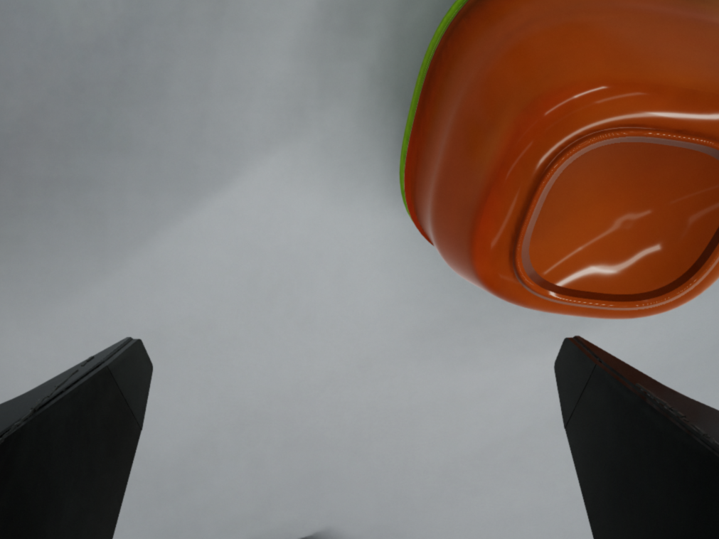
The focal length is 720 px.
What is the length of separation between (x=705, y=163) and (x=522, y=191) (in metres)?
0.040

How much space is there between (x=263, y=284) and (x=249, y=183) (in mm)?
48

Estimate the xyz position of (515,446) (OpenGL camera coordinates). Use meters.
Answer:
(0.077, -0.088, -0.357)

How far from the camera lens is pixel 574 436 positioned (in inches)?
5.49

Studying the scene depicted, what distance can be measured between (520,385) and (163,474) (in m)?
0.185

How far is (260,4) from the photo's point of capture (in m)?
0.213

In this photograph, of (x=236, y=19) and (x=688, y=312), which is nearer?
(x=236, y=19)

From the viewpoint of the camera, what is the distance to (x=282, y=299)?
290 mm

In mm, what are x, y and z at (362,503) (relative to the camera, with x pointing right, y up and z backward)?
(2, -126, -388)

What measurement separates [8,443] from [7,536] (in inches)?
0.50

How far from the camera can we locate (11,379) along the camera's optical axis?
0.319 metres

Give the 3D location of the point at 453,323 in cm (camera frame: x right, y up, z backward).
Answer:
(3.9, -2.3, -30.1)

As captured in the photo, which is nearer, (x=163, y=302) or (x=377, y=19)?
(x=377, y=19)

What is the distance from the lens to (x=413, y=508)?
392 millimetres

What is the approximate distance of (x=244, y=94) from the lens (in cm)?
23.2

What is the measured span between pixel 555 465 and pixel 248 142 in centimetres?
23.4

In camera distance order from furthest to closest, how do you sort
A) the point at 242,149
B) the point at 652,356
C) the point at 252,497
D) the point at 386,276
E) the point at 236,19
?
the point at 252,497, the point at 652,356, the point at 386,276, the point at 242,149, the point at 236,19

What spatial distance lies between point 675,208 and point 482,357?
0.521ft

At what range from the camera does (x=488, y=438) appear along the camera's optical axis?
352 mm

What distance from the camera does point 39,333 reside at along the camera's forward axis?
0.988ft

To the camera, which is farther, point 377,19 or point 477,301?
point 477,301

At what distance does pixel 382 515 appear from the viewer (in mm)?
396

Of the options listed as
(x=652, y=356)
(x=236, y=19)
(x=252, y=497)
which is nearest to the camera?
(x=236, y=19)
